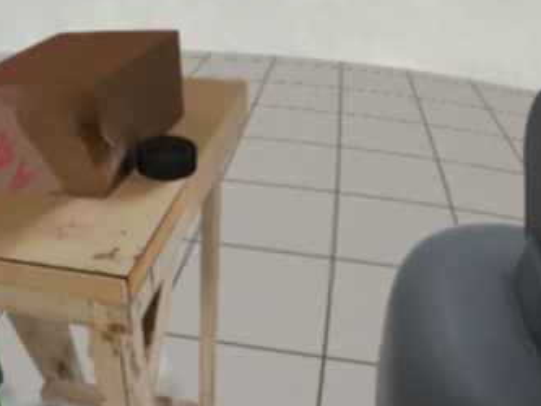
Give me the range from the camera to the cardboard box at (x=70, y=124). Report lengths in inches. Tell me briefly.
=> The camera is 13.3in from the cardboard box at (x=70, y=124).
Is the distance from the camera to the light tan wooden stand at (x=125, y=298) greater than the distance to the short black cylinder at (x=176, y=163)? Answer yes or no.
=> No.
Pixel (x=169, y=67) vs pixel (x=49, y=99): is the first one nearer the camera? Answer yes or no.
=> No.
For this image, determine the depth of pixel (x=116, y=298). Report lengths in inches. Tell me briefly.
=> About 11.5in from the camera.
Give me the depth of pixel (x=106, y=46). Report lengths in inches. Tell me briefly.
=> Maybe 16.2in.
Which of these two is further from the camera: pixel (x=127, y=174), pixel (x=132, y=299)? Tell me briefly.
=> Pixel (x=127, y=174) sits farther back.
